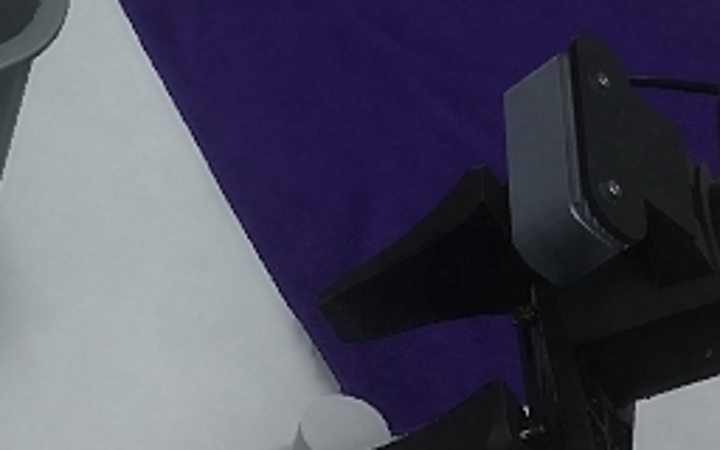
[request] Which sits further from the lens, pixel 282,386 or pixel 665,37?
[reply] Pixel 665,37 is further away.
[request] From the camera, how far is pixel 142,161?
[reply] Looks like 1091 mm.
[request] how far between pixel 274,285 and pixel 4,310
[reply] That's roughly 119 mm.
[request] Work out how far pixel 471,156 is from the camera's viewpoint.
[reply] It's roughly 1144 mm from the lens.
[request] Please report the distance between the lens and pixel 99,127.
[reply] Around 1099 mm.
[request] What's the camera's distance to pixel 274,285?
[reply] Maybe 1060 mm.
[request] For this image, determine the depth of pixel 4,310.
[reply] About 1012 mm.
